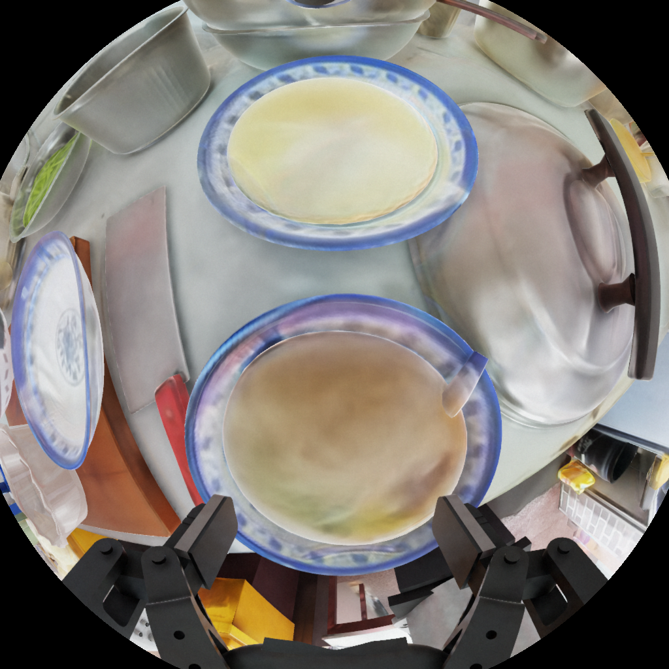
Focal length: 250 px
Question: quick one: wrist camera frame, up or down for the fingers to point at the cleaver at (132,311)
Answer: up

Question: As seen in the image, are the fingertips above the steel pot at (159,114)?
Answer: no

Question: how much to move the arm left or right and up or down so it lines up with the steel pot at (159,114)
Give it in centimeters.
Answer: left by 15.9 centimeters, up by 27.6 centimeters

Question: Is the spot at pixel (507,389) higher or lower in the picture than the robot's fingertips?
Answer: higher

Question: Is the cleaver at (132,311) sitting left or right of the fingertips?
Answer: left

